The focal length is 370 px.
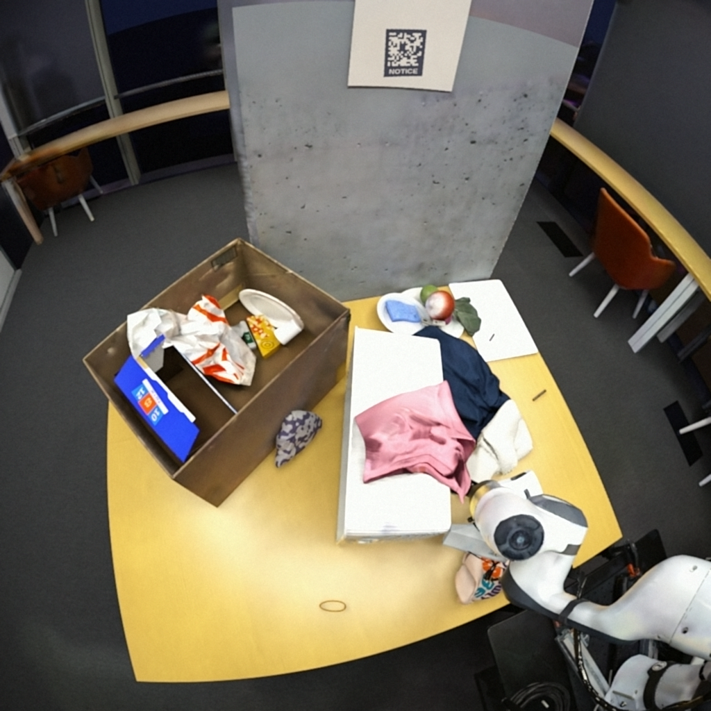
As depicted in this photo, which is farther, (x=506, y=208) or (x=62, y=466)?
(x=62, y=466)

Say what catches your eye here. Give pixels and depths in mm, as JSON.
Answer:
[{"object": "yellow box", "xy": [260, 332], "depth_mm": 884}, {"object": "crumpled bag", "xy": [205, 349], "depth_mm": 728}, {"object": "pink cloth", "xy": [442, 442], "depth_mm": 546}, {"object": "white towel", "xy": [511, 432], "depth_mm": 823}, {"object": "blue box", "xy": [179, 416], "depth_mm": 598}, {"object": "white board", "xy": [511, 346], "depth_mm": 1032}]

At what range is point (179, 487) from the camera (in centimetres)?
76.1

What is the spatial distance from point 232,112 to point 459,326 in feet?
2.661

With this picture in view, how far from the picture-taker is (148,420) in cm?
57.4

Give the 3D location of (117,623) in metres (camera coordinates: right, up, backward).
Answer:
(-1.023, -1.152, -1.056)

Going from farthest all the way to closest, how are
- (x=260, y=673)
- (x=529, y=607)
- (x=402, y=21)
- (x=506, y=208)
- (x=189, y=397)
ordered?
(x=506, y=208) > (x=189, y=397) > (x=260, y=673) > (x=402, y=21) > (x=529, y=607)

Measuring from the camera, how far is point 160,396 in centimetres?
60.5

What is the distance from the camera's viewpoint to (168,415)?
0.592 metres

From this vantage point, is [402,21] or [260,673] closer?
[402,21]

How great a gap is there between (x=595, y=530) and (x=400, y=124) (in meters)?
1.070

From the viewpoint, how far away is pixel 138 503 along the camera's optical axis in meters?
0.727

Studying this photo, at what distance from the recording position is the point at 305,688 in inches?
40.08

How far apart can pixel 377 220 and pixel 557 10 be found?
0.673 m

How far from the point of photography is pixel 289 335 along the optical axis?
84.0 centimetres

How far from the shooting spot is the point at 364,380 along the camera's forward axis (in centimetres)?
62.7

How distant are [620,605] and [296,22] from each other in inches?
37.91

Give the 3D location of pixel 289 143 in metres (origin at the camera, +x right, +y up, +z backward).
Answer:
(-0.128, 0.413, -0.630)
